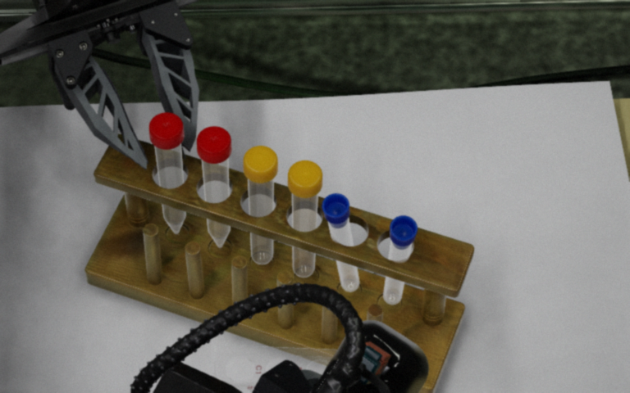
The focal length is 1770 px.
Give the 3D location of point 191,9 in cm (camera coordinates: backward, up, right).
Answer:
(-203.7, 21.5, -14.2)

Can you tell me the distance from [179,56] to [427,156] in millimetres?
210

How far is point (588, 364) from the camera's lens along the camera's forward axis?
113.5cm

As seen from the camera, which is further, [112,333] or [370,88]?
[370,88]

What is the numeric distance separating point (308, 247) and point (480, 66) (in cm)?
98.0

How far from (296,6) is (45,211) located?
89.1 cm

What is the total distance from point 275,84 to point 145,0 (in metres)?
0.883

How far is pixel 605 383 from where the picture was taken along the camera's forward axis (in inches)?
44.40

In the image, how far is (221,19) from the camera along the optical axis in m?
2.066

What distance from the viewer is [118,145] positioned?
1084 millimetres

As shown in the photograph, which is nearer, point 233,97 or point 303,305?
point 303,305

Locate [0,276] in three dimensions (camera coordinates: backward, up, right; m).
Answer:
(-1.169, -0.053, -0.207)

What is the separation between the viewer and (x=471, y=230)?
3.907 ft

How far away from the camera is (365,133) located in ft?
4.045

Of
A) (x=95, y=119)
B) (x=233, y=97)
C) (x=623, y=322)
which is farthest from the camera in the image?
(x=233, y=97)

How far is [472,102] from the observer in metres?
1.248

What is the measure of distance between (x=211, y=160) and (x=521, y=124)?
27.1cm

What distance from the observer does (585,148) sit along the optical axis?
1228 mm

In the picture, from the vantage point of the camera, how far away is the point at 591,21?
2.068m

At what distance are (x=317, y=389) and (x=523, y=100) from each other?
0.643 meters

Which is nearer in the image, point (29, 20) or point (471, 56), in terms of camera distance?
point (29, 20)

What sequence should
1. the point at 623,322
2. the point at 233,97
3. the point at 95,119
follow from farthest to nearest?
the point at 233,97
the point at 623,322
the point at 95,119

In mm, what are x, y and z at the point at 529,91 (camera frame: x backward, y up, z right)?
(-1253, 74, 152)
